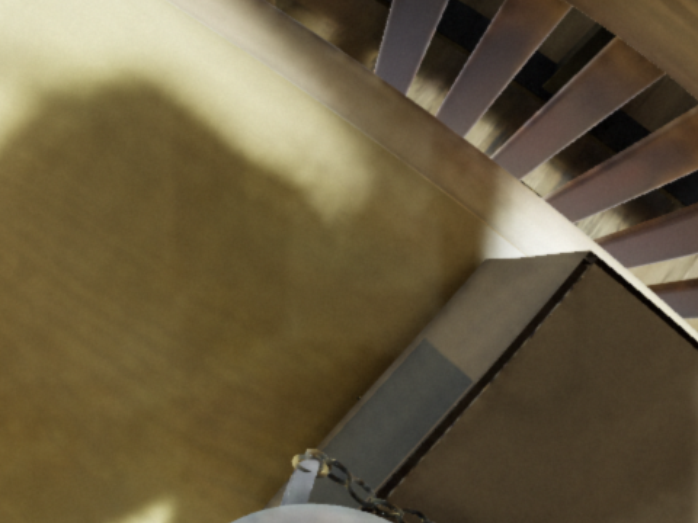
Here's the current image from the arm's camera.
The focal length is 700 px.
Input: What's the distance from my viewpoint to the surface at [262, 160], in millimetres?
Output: 291 millimetres from the camera.
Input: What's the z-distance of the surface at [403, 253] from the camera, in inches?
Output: Close to 11.4 inches.
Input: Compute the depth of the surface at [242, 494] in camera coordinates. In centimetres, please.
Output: That's 29.0 centimetres.
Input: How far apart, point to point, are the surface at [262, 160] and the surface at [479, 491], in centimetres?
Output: 18.2 centimetres
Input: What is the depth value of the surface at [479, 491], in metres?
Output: I'd estimate 0.149 metres.
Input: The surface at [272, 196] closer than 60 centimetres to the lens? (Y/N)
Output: Y
